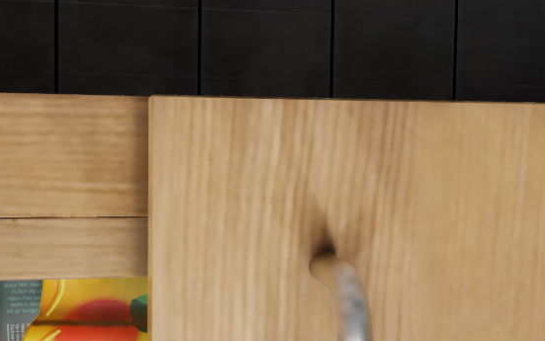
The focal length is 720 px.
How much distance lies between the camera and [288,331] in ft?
0.716

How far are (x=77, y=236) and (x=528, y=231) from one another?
0.144 meters

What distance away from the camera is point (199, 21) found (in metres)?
0.506

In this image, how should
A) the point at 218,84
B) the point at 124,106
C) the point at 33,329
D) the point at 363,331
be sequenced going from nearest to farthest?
1. the point at 363,331
2. the point at 124,106
3. the point at 33,329
4. the point at 218,84

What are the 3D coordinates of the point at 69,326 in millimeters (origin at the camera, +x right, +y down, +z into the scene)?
(-82, 63, 291)

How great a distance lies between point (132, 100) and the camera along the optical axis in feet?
0.750

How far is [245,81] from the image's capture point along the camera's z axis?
1.693ft

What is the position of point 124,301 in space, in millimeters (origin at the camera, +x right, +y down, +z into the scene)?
(-61, 54, 296)

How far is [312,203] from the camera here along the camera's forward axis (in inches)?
8.57

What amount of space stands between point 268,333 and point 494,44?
0.407 metres

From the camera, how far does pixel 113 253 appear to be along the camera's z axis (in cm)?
23.0

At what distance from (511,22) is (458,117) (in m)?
0.368

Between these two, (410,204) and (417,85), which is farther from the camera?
(417,85)

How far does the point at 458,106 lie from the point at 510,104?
18 mm

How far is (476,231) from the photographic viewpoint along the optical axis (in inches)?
9.05

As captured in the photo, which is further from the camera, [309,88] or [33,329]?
[309,88]

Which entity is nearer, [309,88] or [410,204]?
[410,204]

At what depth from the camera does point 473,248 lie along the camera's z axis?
230mm

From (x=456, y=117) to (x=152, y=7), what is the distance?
0.322 metres

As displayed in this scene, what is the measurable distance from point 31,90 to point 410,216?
33.9 cm

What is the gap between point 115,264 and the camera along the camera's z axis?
0.230m

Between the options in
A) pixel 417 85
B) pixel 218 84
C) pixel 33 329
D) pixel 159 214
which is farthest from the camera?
pixel 417 85

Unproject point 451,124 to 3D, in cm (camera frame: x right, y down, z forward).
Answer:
(5.6, -1.4, 22.6)
